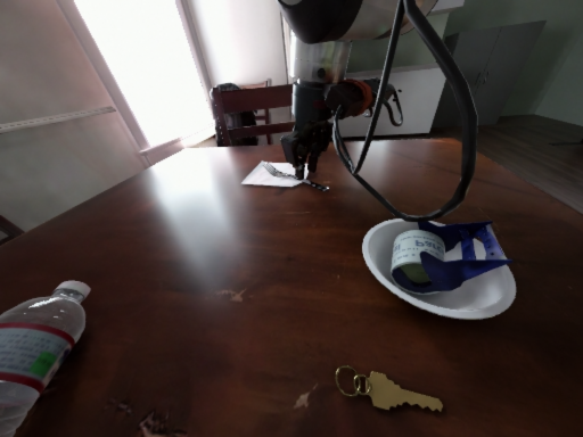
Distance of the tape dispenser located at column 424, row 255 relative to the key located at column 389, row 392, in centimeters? 11.5
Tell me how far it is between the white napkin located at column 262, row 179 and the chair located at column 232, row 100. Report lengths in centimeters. 47.6
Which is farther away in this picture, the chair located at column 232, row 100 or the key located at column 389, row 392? chair
